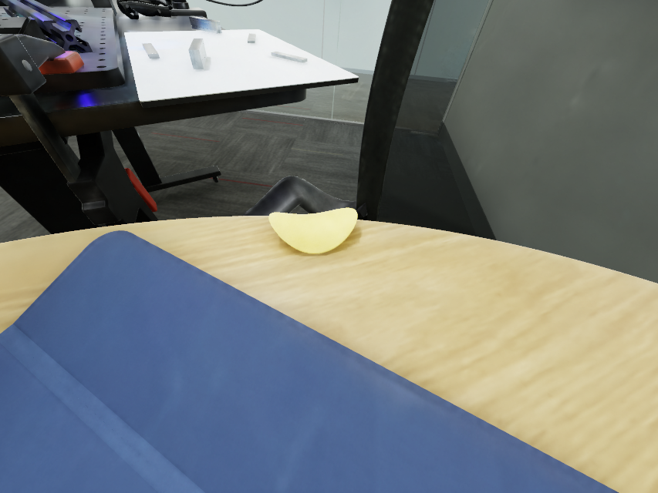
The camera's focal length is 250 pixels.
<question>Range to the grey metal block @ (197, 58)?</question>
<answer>241 millimetres</answer>
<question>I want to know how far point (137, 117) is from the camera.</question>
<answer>207 millimetres</answer>
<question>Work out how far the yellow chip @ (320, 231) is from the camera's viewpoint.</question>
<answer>147 millimetres</answer>
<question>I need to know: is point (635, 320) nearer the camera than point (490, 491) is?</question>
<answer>no</answer>
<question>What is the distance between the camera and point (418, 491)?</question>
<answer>70 millimetres</answer>
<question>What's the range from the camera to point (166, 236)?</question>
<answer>145 millimetres</answer>
